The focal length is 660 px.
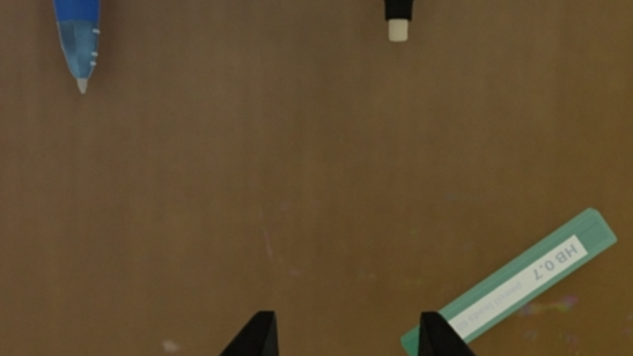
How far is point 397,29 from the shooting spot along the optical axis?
0.141 m

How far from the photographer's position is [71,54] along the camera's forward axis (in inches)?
7.07

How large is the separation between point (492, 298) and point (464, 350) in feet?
0.311

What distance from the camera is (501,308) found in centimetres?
18.2

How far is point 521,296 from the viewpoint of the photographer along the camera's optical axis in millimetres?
181

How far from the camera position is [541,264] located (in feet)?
0.590

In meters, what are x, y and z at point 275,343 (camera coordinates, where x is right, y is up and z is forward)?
(-0.007, -0.027, 0.111)

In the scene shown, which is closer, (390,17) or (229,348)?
(229,348)

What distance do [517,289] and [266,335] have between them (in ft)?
0.340

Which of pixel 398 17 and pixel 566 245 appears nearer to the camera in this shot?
pixel 398 17

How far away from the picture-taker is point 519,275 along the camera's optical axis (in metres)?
0.181

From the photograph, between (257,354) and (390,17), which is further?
(390,17)

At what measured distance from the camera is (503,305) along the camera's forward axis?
0.597 ft

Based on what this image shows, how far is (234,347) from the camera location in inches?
3.73

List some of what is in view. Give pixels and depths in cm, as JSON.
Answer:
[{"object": "clear green lead case", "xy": [481, 303], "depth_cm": 18.2}]

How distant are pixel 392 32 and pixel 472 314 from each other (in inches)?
3.34

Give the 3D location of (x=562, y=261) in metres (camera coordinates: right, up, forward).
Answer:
(0.068, -0.023, 0.179)
